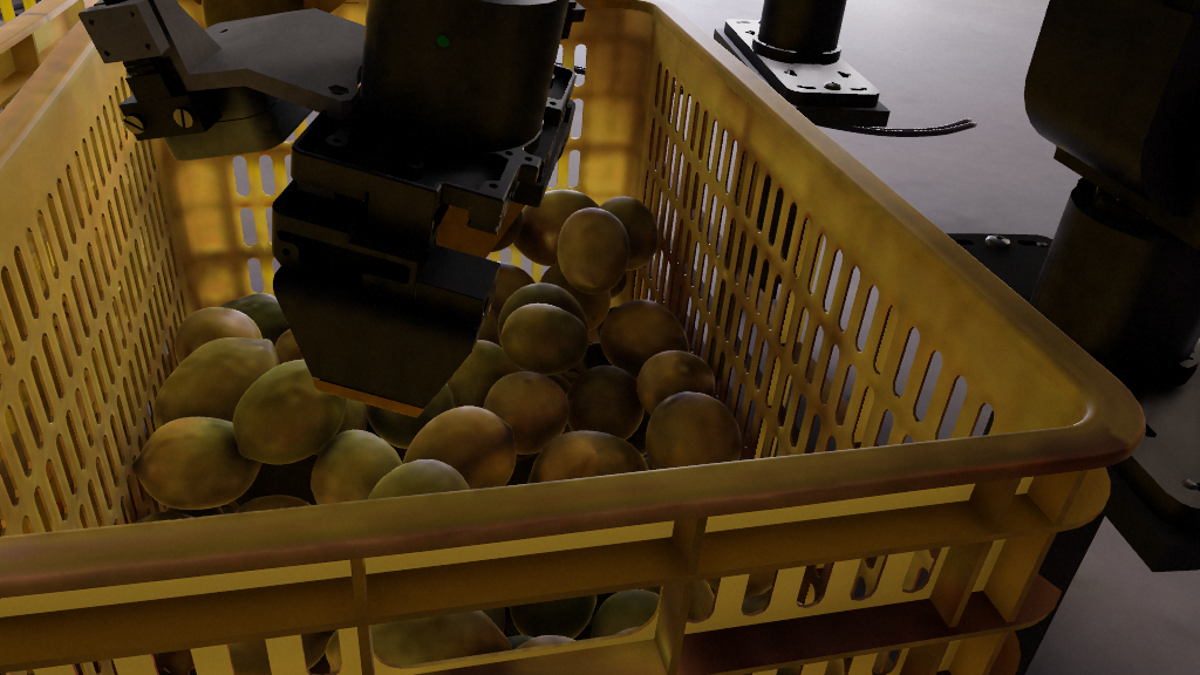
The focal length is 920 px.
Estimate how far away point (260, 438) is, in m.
0.46
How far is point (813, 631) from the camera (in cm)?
25.8
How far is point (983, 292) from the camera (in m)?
0.30
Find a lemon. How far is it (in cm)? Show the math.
Location: (275, 417)
Endpoints: (252, 385), (318, 451)
Size in the image = √((318 - 252)² + (451 - 385)²) = 93 px
Physical size ≈ 4.7 cm
Depth = focal length · physical size / size in the image = 920 · 4.7 / 93 = 46.5 cm
